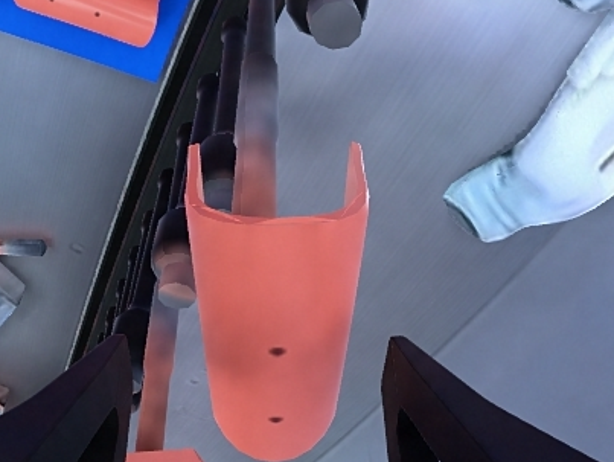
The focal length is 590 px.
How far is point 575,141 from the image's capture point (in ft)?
1.11

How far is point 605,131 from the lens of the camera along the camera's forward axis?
0.34 meters

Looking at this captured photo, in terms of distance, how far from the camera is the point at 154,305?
0.837ft

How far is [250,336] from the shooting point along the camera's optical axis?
101 mm

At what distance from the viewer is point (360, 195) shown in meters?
0.10

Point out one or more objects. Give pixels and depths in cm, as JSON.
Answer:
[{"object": "white glove", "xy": [591, 125], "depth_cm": 34.0}]

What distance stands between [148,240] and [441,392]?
279 mm

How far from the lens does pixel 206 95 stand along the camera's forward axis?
1.057 feet

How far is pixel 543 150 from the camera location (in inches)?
13.64

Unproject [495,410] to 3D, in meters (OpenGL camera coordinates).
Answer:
(0.027, -0.025, -0.079)

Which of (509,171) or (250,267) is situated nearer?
(250,267)

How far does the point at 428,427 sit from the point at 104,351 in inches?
2.23

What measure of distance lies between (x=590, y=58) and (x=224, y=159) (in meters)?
0.24

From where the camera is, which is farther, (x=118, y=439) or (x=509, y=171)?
(x=509, y=171)

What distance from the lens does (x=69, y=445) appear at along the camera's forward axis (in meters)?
0.07

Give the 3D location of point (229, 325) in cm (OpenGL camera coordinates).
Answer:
(-1.4, -1.7, -10.2)

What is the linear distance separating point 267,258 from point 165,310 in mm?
175
